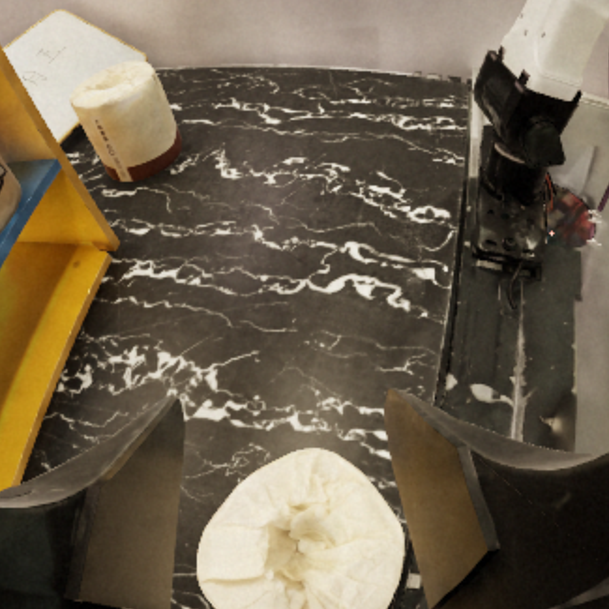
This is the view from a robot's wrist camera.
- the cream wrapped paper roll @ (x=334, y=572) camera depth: 22.2 cm
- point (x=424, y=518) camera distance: 11.1 cm
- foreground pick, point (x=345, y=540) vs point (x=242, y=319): point (x=345, y=540)
